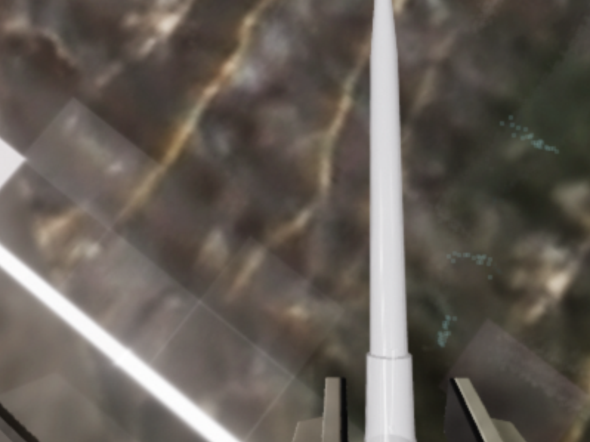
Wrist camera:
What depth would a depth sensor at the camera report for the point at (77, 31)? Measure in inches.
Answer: 5.0 inches.
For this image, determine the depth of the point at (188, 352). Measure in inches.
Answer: 4.3 inches.
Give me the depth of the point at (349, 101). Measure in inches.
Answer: 4.4 inches.
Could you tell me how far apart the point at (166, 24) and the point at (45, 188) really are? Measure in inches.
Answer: 2.6 inches.
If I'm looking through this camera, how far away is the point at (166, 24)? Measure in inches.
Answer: 4.8 inches.
